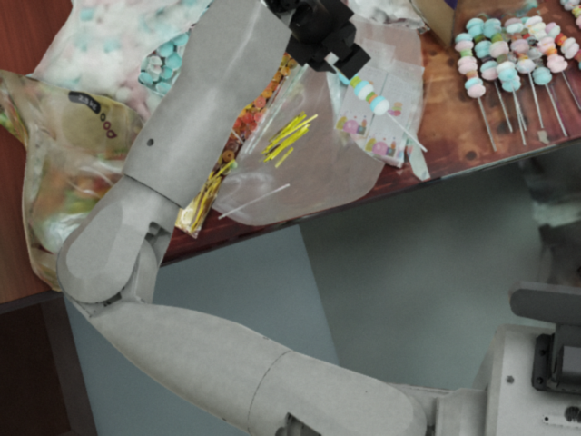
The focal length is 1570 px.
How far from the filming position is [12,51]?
2.379m

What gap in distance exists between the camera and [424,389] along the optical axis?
258.4 cm

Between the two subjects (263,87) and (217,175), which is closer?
(263,87)

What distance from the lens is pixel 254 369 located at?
1.860 meters

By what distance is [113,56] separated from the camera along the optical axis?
2264 mm

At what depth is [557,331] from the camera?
1.681 meters

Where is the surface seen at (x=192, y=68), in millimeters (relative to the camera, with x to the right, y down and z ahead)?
(-125, -191, 2016)

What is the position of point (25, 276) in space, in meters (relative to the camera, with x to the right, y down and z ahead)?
(-0.385, 0.085, 2.288)

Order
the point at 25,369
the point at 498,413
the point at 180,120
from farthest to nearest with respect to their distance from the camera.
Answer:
1. the point at 25,369
2. the point at 180,120
3. the point at 498,413

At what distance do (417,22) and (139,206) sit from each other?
23.36 inches

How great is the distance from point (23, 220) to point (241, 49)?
1.559 feet

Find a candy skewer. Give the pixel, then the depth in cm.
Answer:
[489, 32], 231.0 cm

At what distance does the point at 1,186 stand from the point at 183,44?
342 millimetres

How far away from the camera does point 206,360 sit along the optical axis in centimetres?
188.1

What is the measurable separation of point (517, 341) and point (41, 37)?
98.4cm

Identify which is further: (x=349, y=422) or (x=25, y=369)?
(x=25, y=369)

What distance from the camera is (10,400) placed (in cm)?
255.1

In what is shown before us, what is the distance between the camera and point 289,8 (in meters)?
2.048
